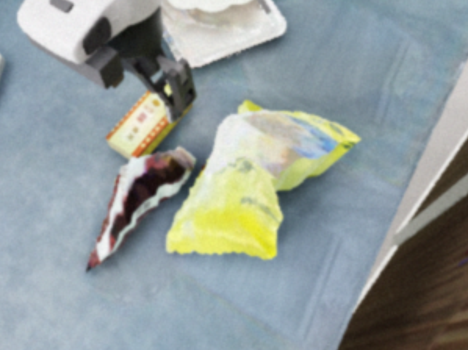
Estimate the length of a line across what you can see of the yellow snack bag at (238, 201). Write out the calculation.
True size: about 20.9 cm
Edges: (201, 253), (304, 112)
Apparent size = sqrt((304 - 201)^2 + (253 - 112)^2) = 175 px
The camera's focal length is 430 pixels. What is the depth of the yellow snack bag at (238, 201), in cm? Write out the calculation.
Depth = focal length * true size / apparent size = 430 * 20.9 / 175 = 51.4 cm
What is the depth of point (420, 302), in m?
0.689
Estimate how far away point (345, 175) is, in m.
0.574
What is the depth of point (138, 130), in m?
0.566
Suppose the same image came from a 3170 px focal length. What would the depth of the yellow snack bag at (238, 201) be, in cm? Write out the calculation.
Depth = focal length * true size / apparent size = 3170 * 20.9 / 175 = 378.6 cm
